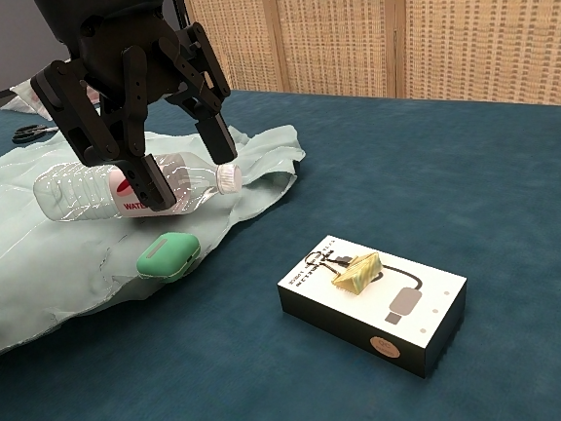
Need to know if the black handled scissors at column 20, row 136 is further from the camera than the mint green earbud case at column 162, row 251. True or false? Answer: true
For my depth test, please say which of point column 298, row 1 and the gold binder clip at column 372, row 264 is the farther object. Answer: point column 298, row 1
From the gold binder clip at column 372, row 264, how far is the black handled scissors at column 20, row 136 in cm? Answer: 81.1
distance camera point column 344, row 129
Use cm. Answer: 60.2
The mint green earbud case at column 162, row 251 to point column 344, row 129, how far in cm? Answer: 34.4
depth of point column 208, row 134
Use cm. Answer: 33.2
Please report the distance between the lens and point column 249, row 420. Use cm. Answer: 24.8
